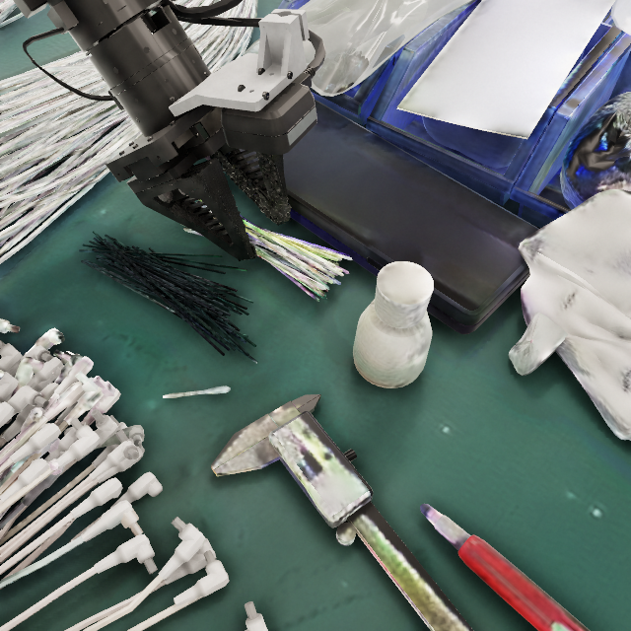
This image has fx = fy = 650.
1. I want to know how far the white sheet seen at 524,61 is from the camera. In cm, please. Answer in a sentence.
The camera is 48.9 centimeters from the white sheet seen at 524,61.
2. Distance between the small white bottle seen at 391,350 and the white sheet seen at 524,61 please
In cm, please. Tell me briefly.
Estimated: 26.7 centimeters.
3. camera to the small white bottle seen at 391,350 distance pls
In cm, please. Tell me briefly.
Maybe 36.8 centimeters.
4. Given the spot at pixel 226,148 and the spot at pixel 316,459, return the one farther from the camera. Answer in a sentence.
I'd go with the spot at pixel 226,148.
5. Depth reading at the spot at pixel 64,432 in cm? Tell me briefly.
Depth: 37.1 centimeters.
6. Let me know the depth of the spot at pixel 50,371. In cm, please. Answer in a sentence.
The camera is 38.4 centimeters from the spot at pixel 50,371.
